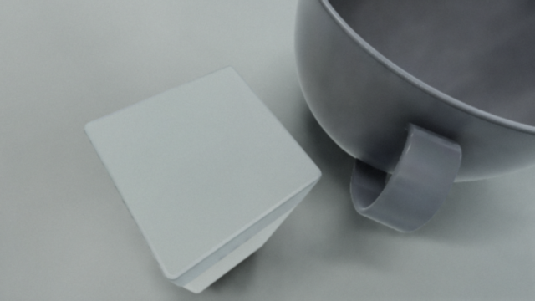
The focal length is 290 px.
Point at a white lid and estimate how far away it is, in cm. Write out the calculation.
Location: (221, 190)
Edges: (127, 209), (281, 123)
Span in the image = sqrt((281 - 127)^2 + (209 - 123)^2) = 176 px
Real span: about 5.6 cm
Depth = focal length * real span / span in the image = 290 * 5.6 / 176 = 9.2 cm
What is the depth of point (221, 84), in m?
0.108
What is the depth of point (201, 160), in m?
0.092
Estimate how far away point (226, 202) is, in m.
0.087
